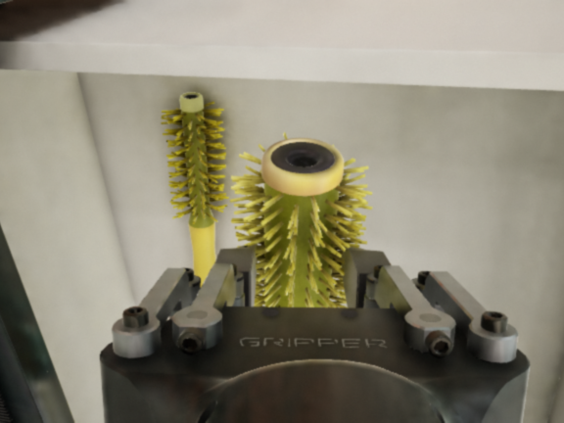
the small green round brush at (190, 113) range from camera ... 32.3 centimetres
the spot at (125, 235) range from camera ... 42.1 centimetres
the spot at (258, 264) range from camera ... 21.4 centimetres
the spot at (280, 154) range from camera ... 20.1 centimetres
the spot at (23, 41) range from camera ... 22.1 centimetres
the spot at (232, 26) range from camera ... 22.2 centimetres
